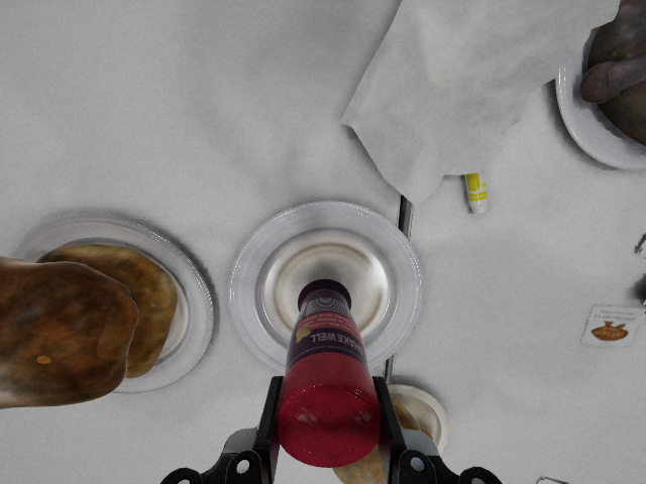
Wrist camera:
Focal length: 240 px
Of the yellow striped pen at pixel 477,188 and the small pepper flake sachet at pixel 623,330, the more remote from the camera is the small pepper flake sachet.
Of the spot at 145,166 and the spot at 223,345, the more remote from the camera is the spot at 223,345.
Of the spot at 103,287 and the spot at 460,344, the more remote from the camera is the spot at 460,344.
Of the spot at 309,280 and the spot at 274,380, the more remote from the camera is the spot at 309,280.
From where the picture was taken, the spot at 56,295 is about 155 millimetres away.
